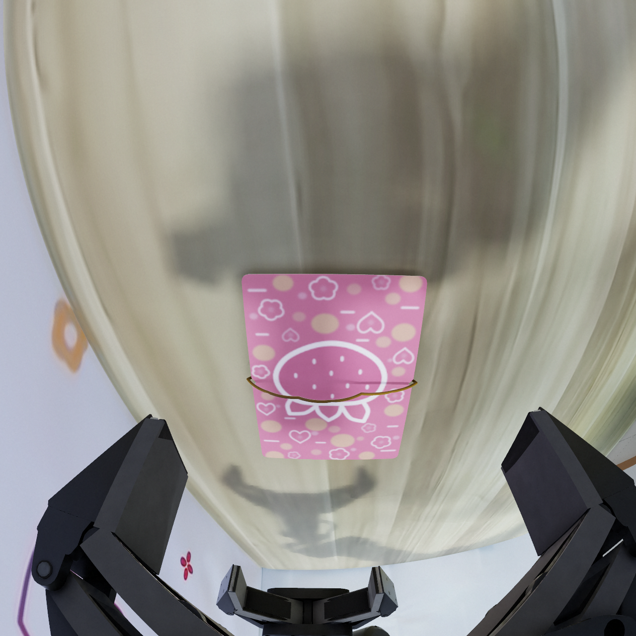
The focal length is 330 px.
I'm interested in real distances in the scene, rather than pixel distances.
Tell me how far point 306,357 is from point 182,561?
0.266m

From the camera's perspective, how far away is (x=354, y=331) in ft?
0.591

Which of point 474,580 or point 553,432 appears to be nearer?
point 553,432

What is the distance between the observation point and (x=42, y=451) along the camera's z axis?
0.128 m

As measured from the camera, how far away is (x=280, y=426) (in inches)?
8.25

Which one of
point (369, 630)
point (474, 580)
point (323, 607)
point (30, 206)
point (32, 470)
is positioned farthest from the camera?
point (474, 580)

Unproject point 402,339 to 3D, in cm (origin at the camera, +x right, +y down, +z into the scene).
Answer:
(4.8, 1.2, 18.1)

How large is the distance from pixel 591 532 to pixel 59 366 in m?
0.256

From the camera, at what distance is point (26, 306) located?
137 millimetres

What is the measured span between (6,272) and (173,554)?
280 millimetres

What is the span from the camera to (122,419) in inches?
9.19

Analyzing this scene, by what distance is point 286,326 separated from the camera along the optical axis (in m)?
0.180

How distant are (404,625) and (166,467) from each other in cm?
69.9

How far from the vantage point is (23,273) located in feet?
0.447

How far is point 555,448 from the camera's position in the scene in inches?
2.67

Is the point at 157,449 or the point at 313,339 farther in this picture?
the point at 313,339

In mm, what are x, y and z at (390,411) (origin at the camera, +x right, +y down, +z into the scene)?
(47, 60, 203)
